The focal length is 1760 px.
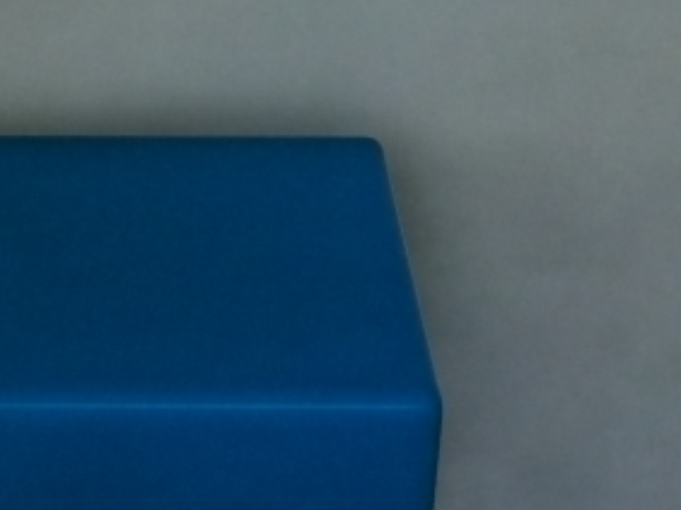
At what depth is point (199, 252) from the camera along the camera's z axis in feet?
0.54

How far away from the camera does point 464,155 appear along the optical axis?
0.627 feet

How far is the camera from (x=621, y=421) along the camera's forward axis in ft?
0.69

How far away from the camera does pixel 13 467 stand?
0.15 m

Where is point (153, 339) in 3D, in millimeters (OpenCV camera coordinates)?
(-16, 7, 151)

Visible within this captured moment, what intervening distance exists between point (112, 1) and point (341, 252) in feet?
0.12

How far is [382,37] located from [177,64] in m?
0.02

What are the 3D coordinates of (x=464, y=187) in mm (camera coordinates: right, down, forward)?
(13, -7, 193)

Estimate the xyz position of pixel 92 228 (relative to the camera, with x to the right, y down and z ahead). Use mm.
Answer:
(-24, -3, 167)

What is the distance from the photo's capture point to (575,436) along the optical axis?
21.2 centimetres

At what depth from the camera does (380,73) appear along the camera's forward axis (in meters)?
0.18

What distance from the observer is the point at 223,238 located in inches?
6.57

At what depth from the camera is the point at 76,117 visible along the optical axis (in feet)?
0.61

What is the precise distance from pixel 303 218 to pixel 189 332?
23 mm

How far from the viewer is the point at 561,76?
0.19 m
